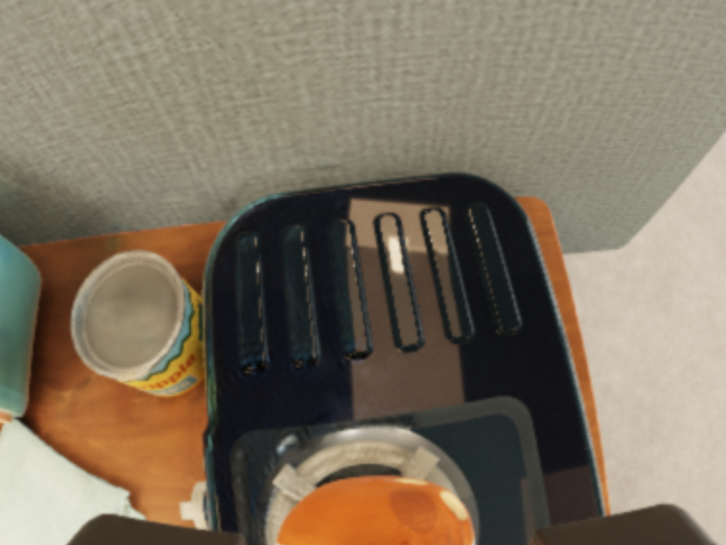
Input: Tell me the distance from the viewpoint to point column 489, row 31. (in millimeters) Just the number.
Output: 177
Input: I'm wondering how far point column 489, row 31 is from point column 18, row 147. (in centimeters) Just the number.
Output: 25.6
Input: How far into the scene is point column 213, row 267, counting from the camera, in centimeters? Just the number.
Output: 21.8
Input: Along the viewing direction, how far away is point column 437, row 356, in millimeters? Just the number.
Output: 200
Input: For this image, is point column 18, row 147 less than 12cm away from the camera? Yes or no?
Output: no
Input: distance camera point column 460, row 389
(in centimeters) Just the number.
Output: 19.4
